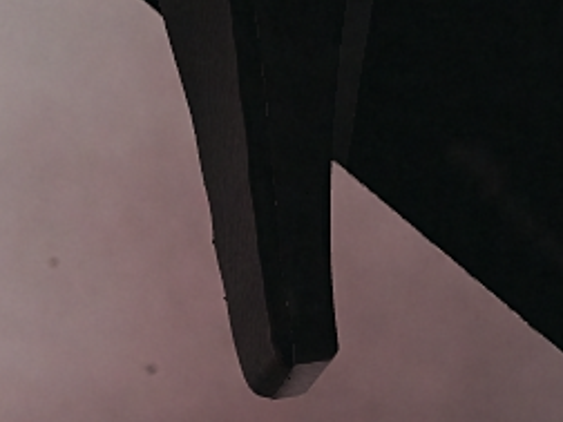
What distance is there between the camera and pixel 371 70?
104.2 centimetres

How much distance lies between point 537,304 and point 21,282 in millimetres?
555

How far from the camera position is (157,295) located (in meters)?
0.493

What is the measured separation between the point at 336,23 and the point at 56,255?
0.419ft

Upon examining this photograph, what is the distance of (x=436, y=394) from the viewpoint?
486 mm

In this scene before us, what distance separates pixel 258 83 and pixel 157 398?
0.381 feet

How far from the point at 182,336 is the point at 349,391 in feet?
0.080

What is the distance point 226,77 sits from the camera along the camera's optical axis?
38.2 cm

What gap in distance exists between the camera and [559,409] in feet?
1.596

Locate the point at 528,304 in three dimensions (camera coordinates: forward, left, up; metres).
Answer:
(1.039, -0.072, -0.027)

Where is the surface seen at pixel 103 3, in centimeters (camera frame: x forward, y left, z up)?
(52.6, 2.6, 3.1)

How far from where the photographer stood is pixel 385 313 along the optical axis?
0.494 m

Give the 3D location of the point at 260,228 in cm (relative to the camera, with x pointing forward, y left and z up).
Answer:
(37.2, 0.2, -0.2)

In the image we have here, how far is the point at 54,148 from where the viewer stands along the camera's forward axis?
1.666ft

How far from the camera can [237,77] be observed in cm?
37.5

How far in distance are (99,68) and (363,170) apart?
559mm

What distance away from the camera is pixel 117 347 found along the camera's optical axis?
0.487 meters
